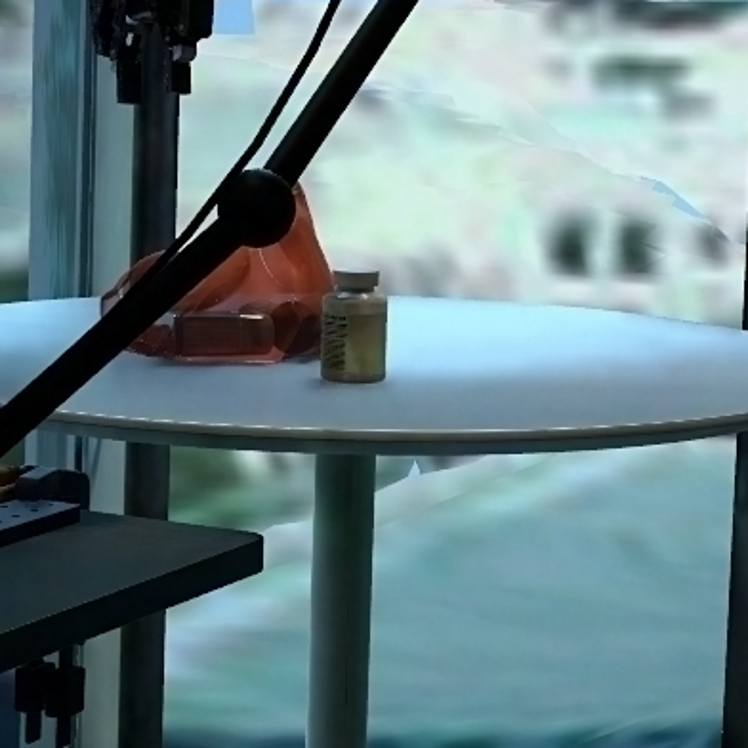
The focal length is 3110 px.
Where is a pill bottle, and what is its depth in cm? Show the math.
Location: (350, 325)
Opposite edges: (353, 288), (353, 383)
Size in the image = 383 − 288 = 95 px
Physical size ≈ 8.0 cm
Distance from the camera = focal length × physical size / size in the image = 3110 × 8.0 / 95 = 261.9 cm
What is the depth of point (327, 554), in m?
2.820
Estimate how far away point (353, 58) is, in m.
1.953
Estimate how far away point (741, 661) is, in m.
3.778
